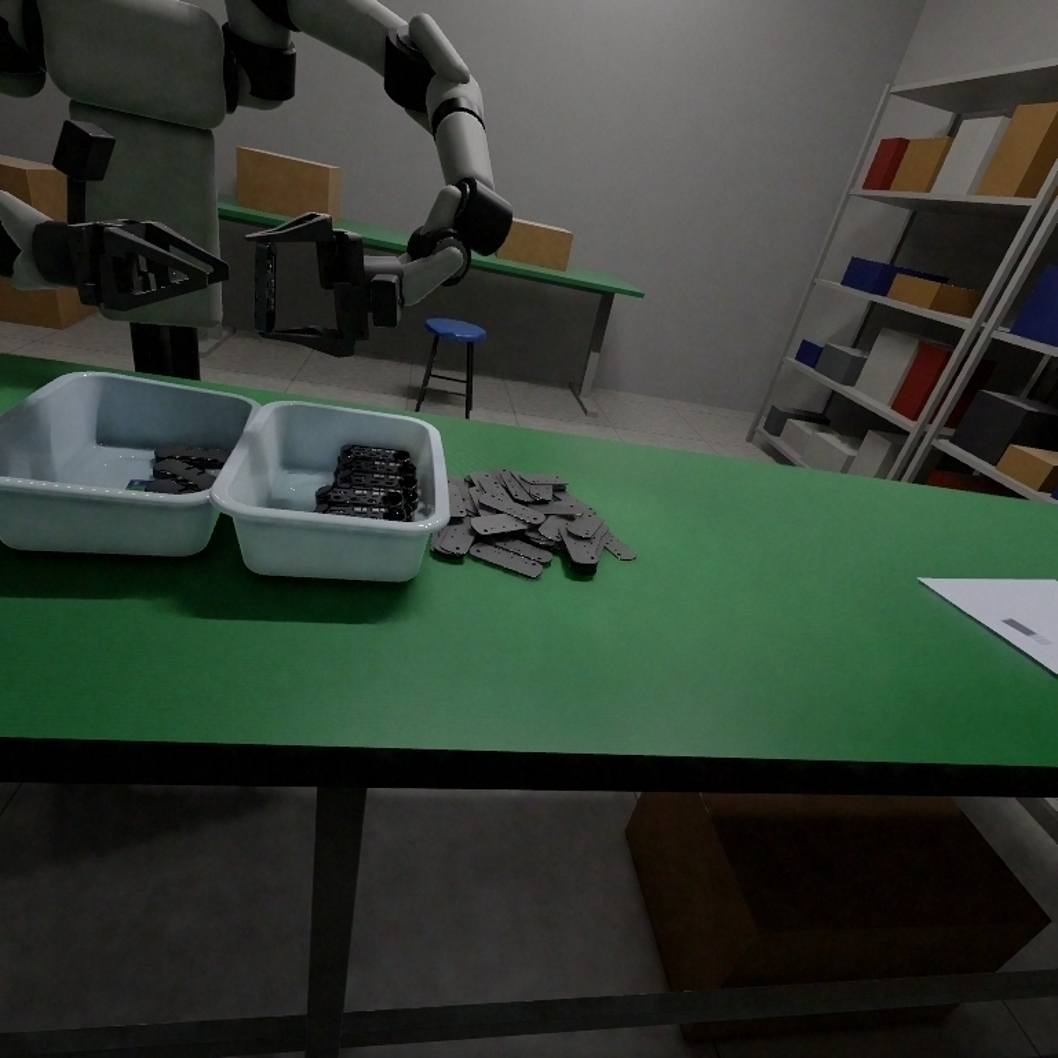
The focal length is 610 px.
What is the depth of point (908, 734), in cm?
56.3
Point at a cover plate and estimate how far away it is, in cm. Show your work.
Position in the image: (509, 561)
Edges: (471, 547), (541, 573)
Size in the image = √((541 - 471)² + (573 - 547)²) = 75 px
Real size ≈ 8.4 cm
Depth = focal length × real size / size in the image = 610 × 8.4 / 75 = 68.3 cm
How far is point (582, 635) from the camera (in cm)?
59.4
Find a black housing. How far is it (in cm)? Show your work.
Position in the image: (336, 493)
Edges: (315, 494), (403, 497)
Size in the image = √((403 - 315)² + (497 - 494)²) = 88 px
Real size ≈ 8.5 cm
Depth = focal length × real size / size in the image = 610 × 8.5 / 88 = 58.9 cm
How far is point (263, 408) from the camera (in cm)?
70.7
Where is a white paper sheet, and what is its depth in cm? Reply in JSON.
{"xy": [1028, 615], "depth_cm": 82.5}
